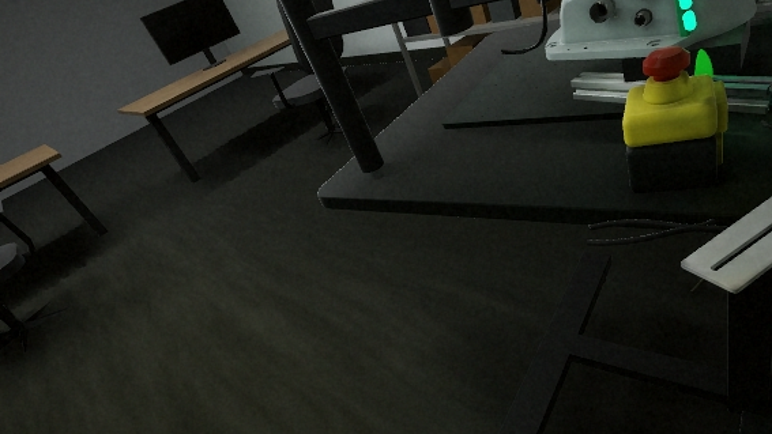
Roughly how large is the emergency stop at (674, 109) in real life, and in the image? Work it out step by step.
True span ≈ 11.6 cm
Endpoints: (669, 46), (681, 189)
Span in the image = √((681 - 669)² + (189 - 46)²) = 144 px
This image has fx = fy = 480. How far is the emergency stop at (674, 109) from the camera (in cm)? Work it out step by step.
Distance from the camera = focal length · true span / span in the image = 480 · 11.6 / 144 = 38.7 cm
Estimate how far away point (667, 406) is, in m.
1.07
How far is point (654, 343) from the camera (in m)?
1.21
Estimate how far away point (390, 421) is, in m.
1.29
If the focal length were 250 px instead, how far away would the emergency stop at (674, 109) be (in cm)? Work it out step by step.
Distance from the camera = focal length · true span / span in the image = 250 · 11.6 / 144 = 20.1 cm
